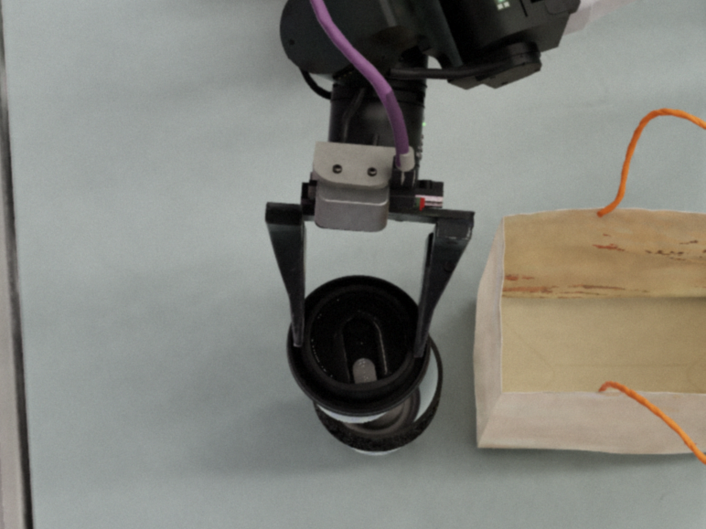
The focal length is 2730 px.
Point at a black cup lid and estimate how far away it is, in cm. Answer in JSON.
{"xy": [384, 341], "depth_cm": 170.3}
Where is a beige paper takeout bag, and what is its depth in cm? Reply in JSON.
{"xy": [628, 362], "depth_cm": 198.1}
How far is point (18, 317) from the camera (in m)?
2.021
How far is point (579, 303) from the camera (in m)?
1.990
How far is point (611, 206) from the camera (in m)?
1.720
